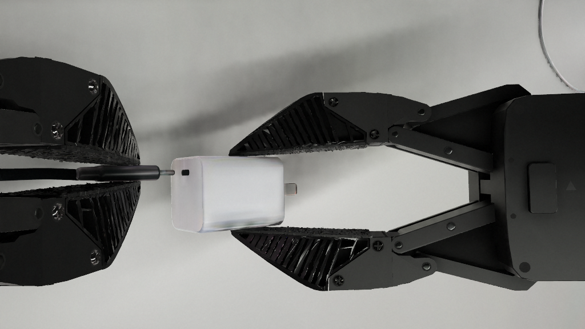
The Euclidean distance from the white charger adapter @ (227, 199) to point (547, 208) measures 13.7 cm.
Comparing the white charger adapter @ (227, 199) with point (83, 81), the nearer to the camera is point (83, 81).
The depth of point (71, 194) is 13.3 cm.
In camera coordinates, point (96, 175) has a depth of 18.3 cm.
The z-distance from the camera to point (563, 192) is 19.2 cm.
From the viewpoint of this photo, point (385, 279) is 21.1 cm away.
